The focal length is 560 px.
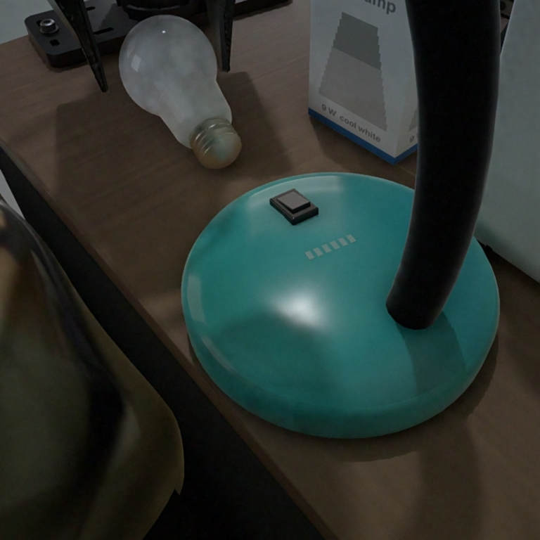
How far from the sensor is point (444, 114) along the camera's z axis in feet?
0.462

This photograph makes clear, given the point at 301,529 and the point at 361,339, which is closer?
the point at 361,339

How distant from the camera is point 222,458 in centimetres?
31.5

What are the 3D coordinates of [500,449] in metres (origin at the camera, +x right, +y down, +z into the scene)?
(0.084, 0.066, 0.205)

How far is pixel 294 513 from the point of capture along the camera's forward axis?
0.241 metres

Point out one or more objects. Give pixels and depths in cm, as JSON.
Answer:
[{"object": "teal desk lamp", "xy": [342, 257], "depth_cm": 22.9}, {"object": "white light bulb", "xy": [176, 93], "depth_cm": 30.5}]

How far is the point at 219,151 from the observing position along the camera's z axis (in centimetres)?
30.1

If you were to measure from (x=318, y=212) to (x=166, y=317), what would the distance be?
8.2 centimetres

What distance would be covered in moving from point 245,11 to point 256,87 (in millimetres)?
104

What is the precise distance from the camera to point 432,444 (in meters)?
0.207

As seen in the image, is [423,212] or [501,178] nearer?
[423,212]

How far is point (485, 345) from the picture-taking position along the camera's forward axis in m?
0.212

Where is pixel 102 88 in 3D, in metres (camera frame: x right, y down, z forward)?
(-0.099, -0.107, 0.330)

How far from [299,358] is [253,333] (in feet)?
0.066

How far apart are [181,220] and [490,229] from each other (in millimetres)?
149

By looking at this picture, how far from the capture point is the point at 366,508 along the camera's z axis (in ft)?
0.632

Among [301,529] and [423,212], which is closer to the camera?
[423,212]

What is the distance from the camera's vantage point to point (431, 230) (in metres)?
0.171
